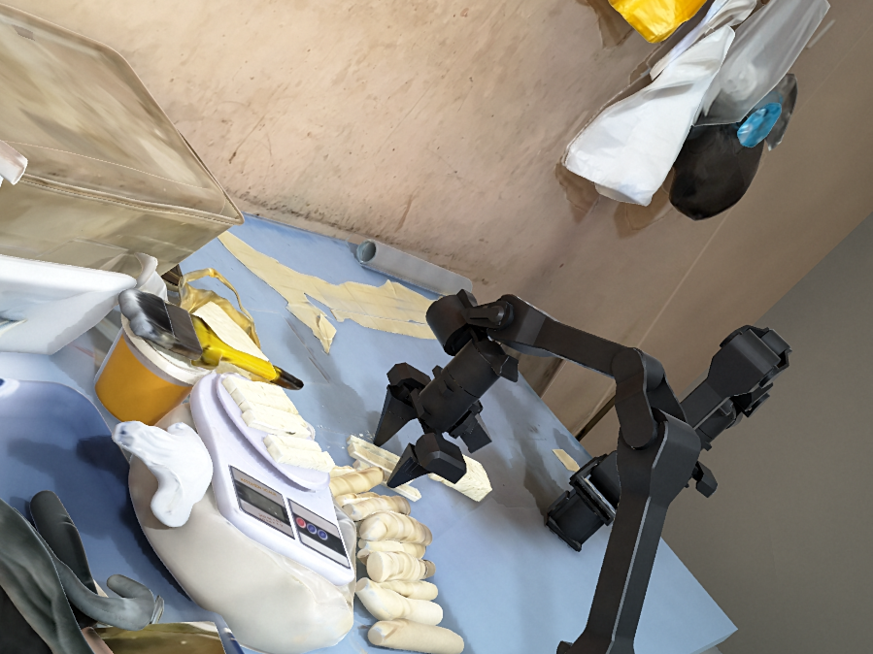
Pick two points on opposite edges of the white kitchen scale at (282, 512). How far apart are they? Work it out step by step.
Real size ≈ 22.6 cm
Opposite edges: (191, 393), (349, 583)
Size in the image = √((349 - 191)² + (583 - 393)²) = 247 px
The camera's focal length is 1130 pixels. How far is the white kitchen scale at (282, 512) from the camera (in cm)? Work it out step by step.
Depth = focal length · real size / size in the image = 1130 · 22.6 / 247 = 103.4 cm
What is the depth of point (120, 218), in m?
1.109
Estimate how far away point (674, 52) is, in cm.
213.7
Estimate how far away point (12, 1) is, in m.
1.247
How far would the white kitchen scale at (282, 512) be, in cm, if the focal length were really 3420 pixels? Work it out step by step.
Depth = focal length · real size / size in the image = 3420 · 22.6 / 247 = 312.9 cm
